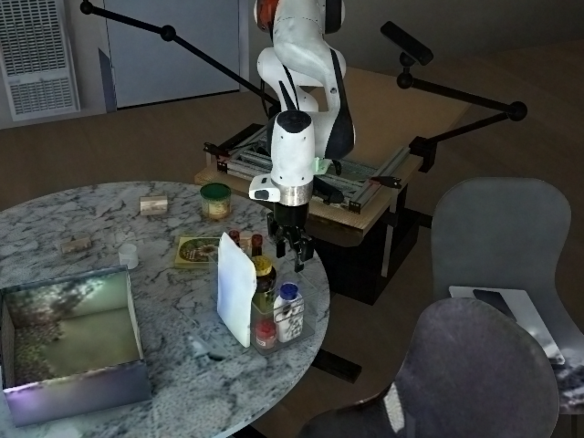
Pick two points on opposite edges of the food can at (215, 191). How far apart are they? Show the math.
Actual size: about 8.7 cm
Edge pixels: (200, 191), (230, 191)
Apparent size = 230 - 200 = 30 px
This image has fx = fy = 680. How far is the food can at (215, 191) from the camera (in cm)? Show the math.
Depth = focal length * actual size / apparent size = 680 * 8.7 / 30 = 197.2 cm
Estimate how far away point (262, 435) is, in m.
2.133
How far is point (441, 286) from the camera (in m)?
2.141
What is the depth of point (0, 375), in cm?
142.3
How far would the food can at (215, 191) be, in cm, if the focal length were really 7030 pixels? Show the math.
Depth = focal length * actual size / apparent size = 7030 * 8.7 / 30 = 2038.7 cm
